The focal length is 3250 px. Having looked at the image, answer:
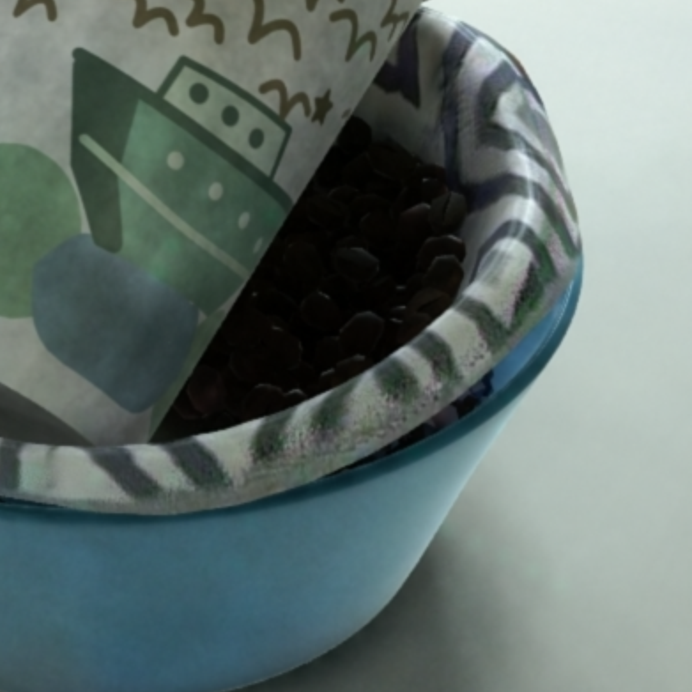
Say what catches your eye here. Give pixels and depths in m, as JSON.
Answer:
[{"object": "white patterned paper cup", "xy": [131, 52], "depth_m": 0.544}]

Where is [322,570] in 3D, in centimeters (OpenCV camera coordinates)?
(-0.4, 4.0, 57.9)

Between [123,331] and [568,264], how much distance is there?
8.0 cm

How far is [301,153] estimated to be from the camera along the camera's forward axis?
1.858 feet

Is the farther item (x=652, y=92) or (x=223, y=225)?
(x=652, y=92)

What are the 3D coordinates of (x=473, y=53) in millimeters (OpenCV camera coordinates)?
(24, -55, 608)

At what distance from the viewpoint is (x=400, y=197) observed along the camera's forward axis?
603 mm

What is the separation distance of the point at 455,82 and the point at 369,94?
0.02 metres

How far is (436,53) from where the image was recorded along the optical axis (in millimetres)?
613

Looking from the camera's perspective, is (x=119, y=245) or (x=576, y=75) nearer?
(x=119, y=245)

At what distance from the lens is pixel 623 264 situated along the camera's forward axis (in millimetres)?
735

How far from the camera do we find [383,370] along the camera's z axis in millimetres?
539

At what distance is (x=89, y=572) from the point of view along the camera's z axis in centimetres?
55.7

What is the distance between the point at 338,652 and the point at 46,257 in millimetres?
120

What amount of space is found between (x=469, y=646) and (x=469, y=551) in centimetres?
3.0

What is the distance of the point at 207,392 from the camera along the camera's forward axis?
0.58 metres

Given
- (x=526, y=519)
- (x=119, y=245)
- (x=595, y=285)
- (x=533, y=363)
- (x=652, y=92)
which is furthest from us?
(x=652, y=92)

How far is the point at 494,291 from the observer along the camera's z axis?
550mm
